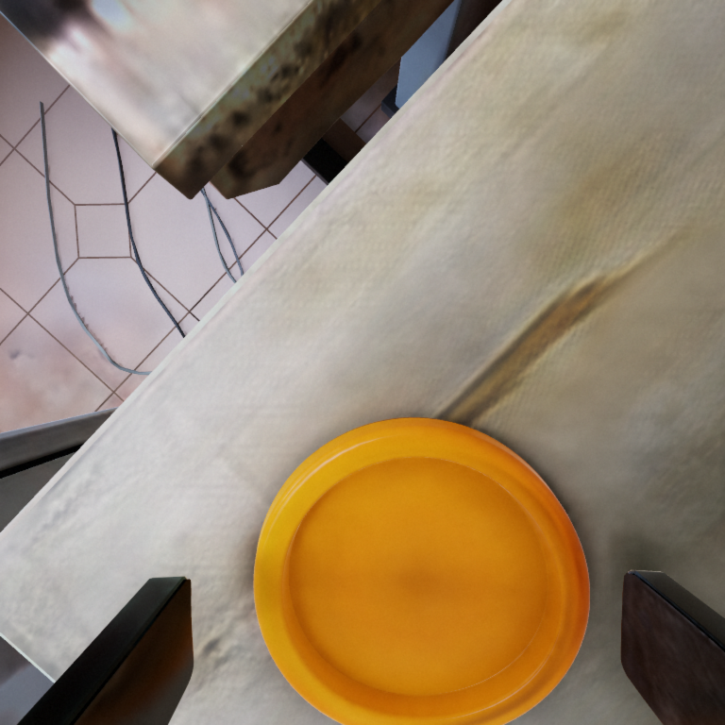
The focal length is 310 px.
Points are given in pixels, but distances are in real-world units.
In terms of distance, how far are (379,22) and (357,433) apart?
8.49 inches

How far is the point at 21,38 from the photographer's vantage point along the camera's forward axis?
92.8 centimetres

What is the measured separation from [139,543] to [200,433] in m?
0.03

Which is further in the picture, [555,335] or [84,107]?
[84,107]

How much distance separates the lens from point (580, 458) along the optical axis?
0.255 ft

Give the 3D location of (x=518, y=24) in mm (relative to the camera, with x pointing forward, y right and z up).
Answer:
(72, 36, 79)

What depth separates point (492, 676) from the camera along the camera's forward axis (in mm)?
78

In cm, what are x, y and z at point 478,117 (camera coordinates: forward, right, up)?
(7.3, 2.7, 5.8)

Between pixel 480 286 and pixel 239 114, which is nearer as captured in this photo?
pixel 480 286

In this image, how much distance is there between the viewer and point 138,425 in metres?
0.08

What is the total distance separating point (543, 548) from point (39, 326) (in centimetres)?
139.7

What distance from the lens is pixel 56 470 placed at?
1.098ft

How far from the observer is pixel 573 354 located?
0.250 ft

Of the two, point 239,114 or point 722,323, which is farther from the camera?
point 239,114

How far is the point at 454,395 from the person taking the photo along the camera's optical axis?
0.252 feet

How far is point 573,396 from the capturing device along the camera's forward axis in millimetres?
77

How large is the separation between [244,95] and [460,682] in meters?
0.21
